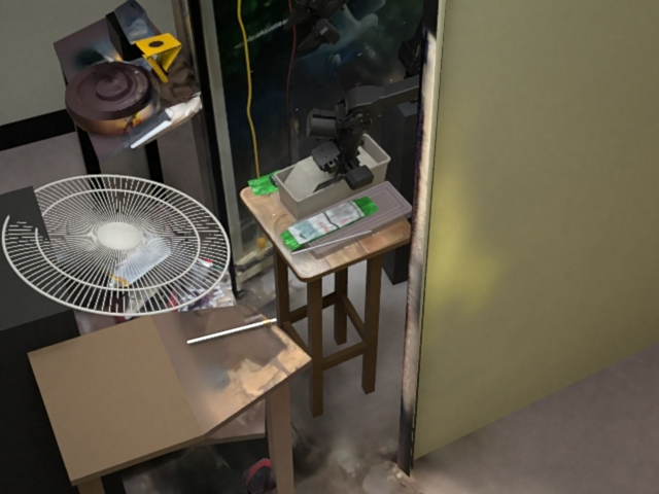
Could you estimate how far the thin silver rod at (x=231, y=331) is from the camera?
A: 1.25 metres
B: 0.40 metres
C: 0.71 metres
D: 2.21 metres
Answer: D
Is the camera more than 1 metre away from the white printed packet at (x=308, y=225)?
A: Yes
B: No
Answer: A
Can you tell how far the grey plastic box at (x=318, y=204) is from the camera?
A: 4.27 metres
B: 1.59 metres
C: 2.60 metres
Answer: C
